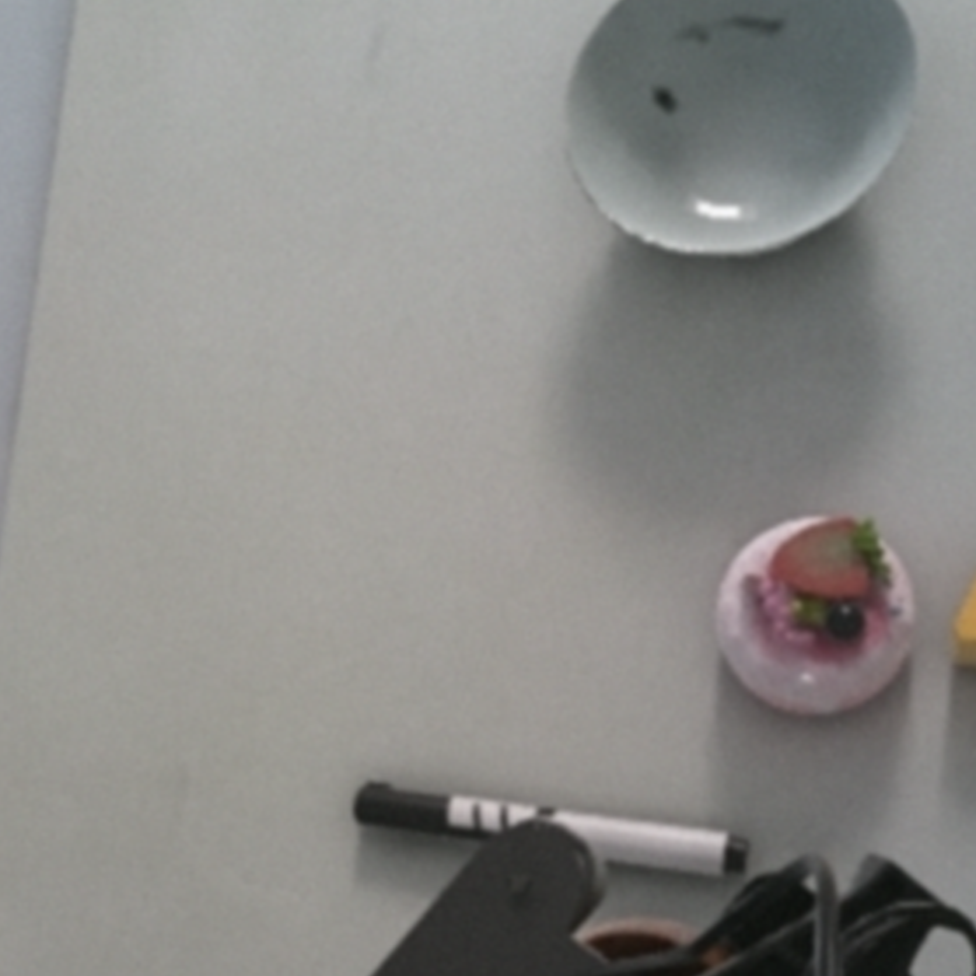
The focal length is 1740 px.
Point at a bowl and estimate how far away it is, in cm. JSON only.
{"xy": [697, 85], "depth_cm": 68.9}
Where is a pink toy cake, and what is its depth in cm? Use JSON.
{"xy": [837, 631], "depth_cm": 59.2}
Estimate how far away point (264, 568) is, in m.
0.724
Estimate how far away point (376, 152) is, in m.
0.749
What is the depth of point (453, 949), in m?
0.421
